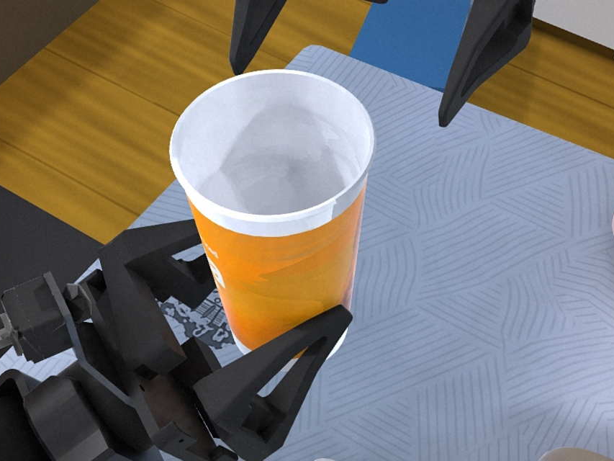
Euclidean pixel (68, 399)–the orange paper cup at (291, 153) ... 15 centimetres
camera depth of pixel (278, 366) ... 53 centimetres
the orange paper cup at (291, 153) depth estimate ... 55 centimetres
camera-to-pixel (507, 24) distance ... 55 centimetres
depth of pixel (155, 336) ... 54 centimetres
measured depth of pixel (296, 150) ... 55 centimetres
